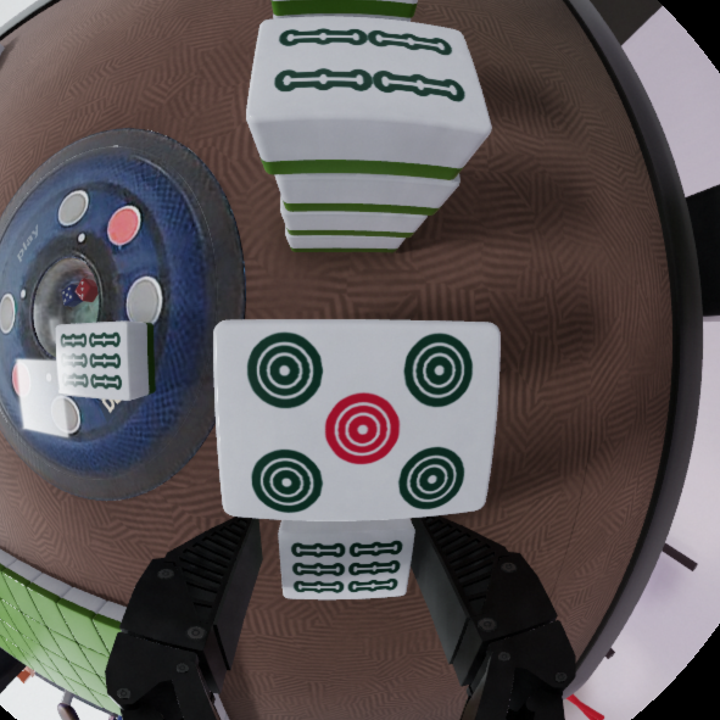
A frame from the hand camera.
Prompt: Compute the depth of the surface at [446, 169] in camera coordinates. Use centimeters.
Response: 7.0

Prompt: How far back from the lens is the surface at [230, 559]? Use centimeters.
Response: 9.0

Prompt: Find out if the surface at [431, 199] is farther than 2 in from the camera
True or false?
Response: true

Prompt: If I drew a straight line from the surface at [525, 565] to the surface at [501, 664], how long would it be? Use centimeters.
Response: 4.3

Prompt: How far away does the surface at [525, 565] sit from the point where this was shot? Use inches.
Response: 3.4

